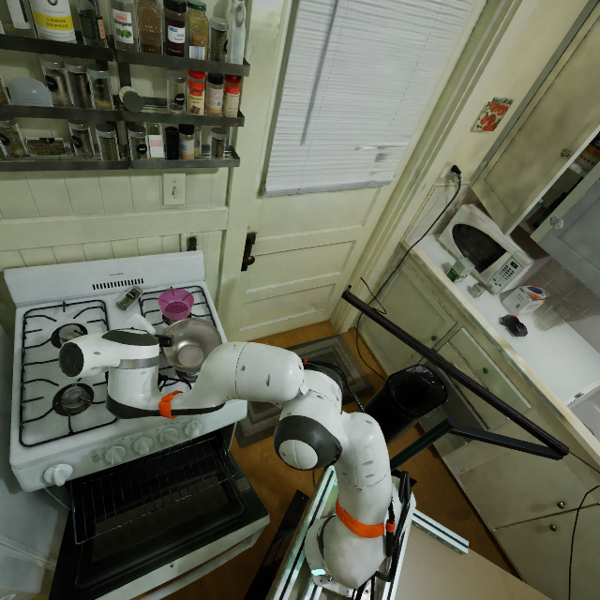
Which is nearer to us in this shot, the waste bin seen at column 401, row 389 or the cabinet door seen at column 536, row 133? the cabinet door
The spice jar seen at column 56, row 81 and the waste bin seen at column 401, row 389: distance in m? 1.881 m
Depth to the spice jar seen at column 56, row 81, please. Measure in m. 0.756 m
The surface at column 100, row 492 is how far from the camera in m? 1.304 m
does the surface at column 68, row 330 sit closer to the lens than the surface at column 204, row 232 does
(Y/N) Y
Say how far the cabinet door seen at column 536, row 133 is from the surface at column 195, row 215. Measure in m. 1.459 m
Check whether the surface at column 466, row 548 lies at a greater depth than the surface at column 267, row 350. (Y/N) Y
